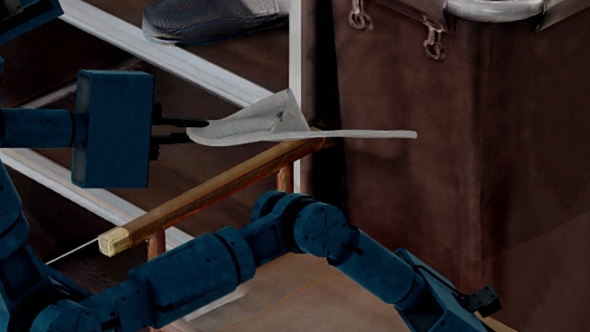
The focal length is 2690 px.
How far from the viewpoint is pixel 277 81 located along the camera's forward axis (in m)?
3.73

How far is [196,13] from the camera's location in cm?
382.8

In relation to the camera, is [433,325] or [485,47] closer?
[433,325]

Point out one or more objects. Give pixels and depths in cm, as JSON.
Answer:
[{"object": "dark blue slipper", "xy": [244, 15], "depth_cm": 382.4}, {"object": "light grey slipper", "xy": [255, 122], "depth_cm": 330.9}]

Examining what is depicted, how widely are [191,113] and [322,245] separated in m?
1.49

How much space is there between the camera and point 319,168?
3647mm

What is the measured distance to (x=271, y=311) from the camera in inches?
136.43

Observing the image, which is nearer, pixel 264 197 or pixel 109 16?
pixel 264 197

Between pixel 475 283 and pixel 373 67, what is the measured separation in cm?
31.3

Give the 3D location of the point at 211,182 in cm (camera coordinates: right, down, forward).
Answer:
(-10.8, 2.2, 347.5)

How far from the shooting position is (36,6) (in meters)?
2.58

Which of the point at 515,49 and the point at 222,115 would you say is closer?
the point at 515,49

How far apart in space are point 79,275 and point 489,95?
124.2 cm

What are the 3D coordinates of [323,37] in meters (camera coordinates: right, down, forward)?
(0.038, -0.169, 3.551)

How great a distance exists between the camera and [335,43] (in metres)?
3.52

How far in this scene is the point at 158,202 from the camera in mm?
4028

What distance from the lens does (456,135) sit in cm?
342.5

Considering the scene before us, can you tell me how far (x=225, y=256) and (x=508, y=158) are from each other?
2.535 ft
